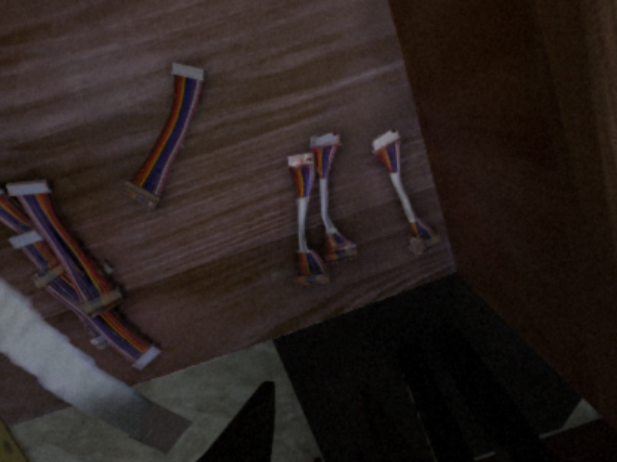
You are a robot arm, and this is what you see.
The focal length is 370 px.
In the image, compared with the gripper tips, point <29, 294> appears higher.
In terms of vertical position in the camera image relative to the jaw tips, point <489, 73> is further up.
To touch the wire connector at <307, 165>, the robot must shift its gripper 1.2 cm left, 2.7 cm up and 19.7 cm forward.
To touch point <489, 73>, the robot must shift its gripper 7.3 cm right, 8.7 cm up and 8.5 cm forward.
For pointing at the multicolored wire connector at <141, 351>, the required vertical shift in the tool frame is down.
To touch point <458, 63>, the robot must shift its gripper 6.9 cm right, 9.4 cm up and 11.4 cm forward.
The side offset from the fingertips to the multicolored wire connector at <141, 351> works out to 14.9 cm left.
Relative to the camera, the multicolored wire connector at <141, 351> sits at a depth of 29.9 cm.
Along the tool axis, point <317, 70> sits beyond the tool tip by 20.7 cm.
